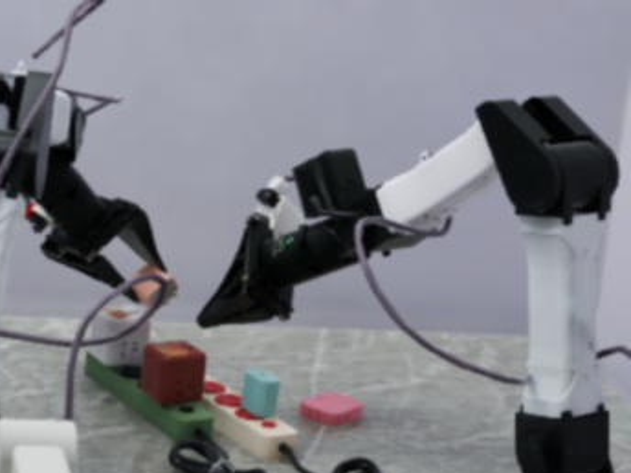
**Question:** Tell me if the red cube plug at (x=184, y=378) would slide into a 0.1 meters opening without touching the sides. (Y/N)
**Answer:** Y.

**Question:** For this image, determine the depth of the pink plug at (x=332, y=409). Roughly is fine. Use a full sentence.
**Answer:** Measured from the camera, the pink plug at (x=332, y=409) is 2.5 meters away.

**Question:** Estimate the camera's range to the light blue plug at (x=257, y=389). Roughly is fine. Use a full sentence.
**Answer:** The range from the camera to the light blue plug at (x=257, y=389) is 2.4 meters.

